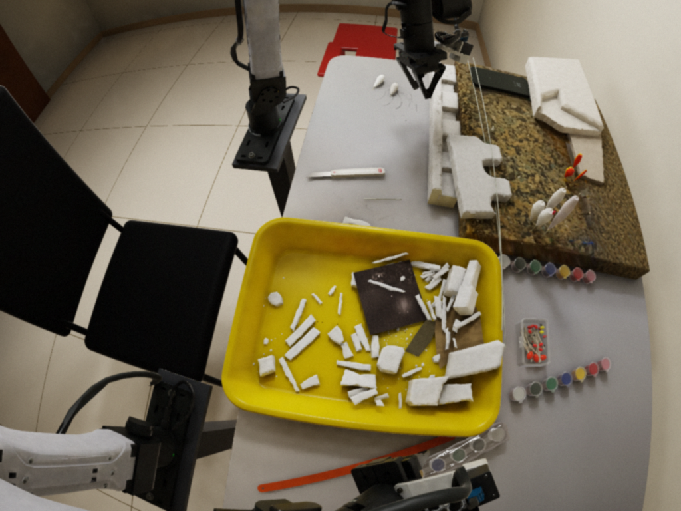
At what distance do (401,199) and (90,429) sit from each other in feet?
5.185

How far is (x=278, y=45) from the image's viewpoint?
491 mm

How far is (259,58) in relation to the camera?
49.9 centimetres

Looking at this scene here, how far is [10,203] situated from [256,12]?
70.5cm

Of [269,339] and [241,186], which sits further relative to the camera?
[241,186]

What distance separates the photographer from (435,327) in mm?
514

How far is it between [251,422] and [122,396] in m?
1.138

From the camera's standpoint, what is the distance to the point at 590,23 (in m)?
0.785

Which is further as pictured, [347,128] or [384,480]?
[347,128]

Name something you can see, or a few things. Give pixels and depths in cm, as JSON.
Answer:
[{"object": "black sandpaper sheet", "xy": [385, 313], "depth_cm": 52.2}, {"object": "long white foam block", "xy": [485, 360], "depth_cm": 44.4}, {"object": "foam offcut", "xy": [360, 380], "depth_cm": 47.7}]

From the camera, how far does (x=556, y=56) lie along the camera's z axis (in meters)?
1.066

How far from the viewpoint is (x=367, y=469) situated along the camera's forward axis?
307 mm

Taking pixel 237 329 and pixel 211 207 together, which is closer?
pixel 237 329

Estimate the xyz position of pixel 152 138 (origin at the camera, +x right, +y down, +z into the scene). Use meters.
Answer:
(-1.129, -0.706, 1.799)

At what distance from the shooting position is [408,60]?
0.554m

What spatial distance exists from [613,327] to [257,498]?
68.0cm

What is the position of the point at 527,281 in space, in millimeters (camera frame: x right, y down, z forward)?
(329, 45, 549)

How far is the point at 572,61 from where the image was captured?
705mm
